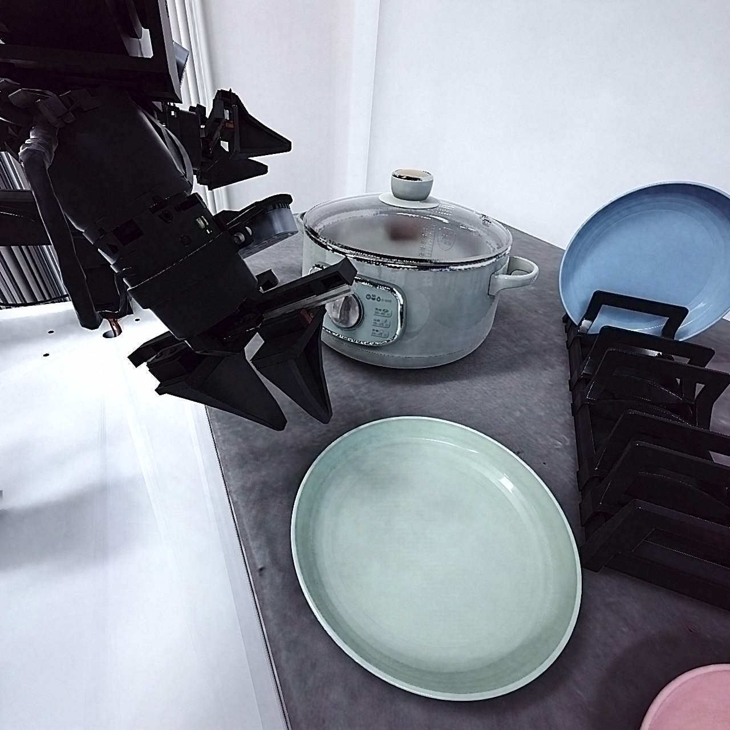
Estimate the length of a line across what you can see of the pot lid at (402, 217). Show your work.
True size ≈ 21.3 cm
Edges: (303, 217), (491, 217)
Size in pixels = 491 - 303 = 188 px
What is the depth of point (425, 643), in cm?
22.5
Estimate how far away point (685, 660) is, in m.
0.230
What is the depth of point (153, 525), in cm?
27.0
